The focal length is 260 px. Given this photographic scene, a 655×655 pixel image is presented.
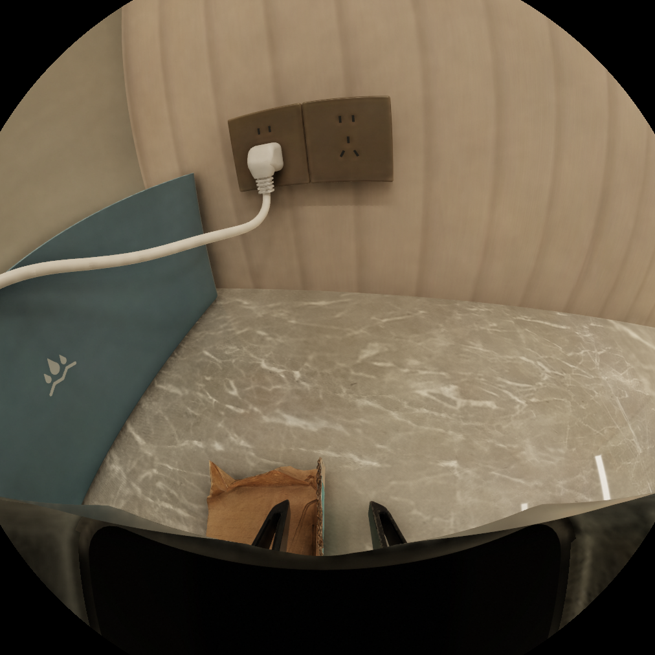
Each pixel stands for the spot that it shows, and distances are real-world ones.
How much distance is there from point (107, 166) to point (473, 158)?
44.0cm

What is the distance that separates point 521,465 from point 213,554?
8.56 inches

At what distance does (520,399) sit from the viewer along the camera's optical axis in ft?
0.600

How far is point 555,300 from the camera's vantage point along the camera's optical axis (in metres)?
0.263

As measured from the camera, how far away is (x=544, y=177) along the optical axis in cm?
18.0

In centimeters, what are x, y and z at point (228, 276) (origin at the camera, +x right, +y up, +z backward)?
(-14.7, 7.6, -36.6)

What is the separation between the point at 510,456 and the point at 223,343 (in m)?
0.296

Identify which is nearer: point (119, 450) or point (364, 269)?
point (119, 450)

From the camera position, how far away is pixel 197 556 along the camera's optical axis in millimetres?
11

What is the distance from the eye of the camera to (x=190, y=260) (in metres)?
0.285

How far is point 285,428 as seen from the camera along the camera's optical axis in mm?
193

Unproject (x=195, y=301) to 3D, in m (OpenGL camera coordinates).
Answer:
(-0.168, 0.033, -0.305)

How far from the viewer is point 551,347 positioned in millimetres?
222

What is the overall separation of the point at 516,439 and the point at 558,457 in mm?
45

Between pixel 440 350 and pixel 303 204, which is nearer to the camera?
pixel 440 350

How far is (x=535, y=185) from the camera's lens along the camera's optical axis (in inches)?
7.47

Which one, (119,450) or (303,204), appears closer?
(119,450)
